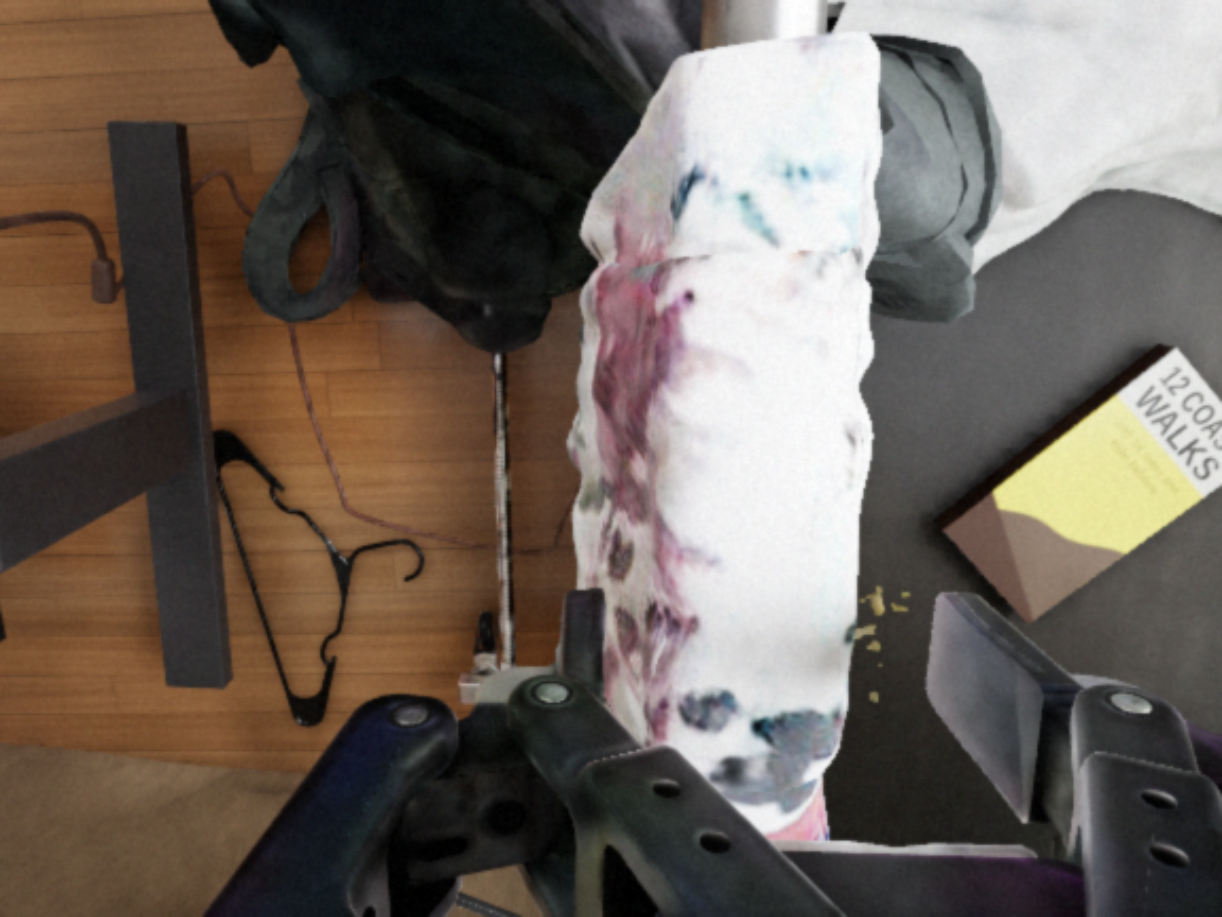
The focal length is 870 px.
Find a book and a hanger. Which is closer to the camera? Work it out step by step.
Book: at (1089, 508), depth ≈ 55.7 cm
Hanger: at (230, 451), depth ≈ 107.7 cm
Compare the depths: 55.7 < 107.7
Closer: book
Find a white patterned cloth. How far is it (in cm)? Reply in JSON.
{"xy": [756, 319], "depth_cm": 14.8}
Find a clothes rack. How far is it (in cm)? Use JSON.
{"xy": [489, 650], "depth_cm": 104.3}
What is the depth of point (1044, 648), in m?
0.604
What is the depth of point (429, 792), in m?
0.110
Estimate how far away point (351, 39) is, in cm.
45.5
